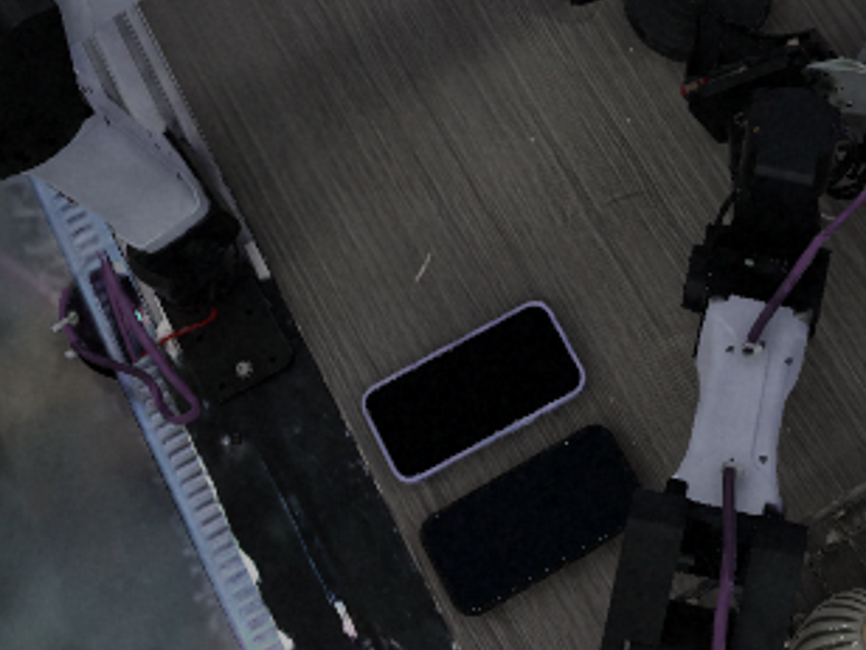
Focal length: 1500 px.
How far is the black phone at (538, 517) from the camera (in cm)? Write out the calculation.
True size ~ 15.0 cm
Opposite edges: (439, 574), (629, 465)
Apparent size = sqrt((629 - 439)**2 + (574 - 465)**2) = 219 px
Depth = focal length * true size / apparent size = 1500 * 15.0 / 219 = 102.7 cm
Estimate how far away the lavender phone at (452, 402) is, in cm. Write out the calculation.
True size ~ 15.0 cm
Opposite edges: (380, 442), (567, 341)
Apparent size = sqrt((567 - 380)**2 + (442 - 341)**2) = 213 px
Depth = focal length * true size / apparent size = 1500 * 15.0 / 213 = 105.6 cm
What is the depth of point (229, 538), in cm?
106.0
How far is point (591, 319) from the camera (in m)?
1.085
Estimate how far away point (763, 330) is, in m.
0.893
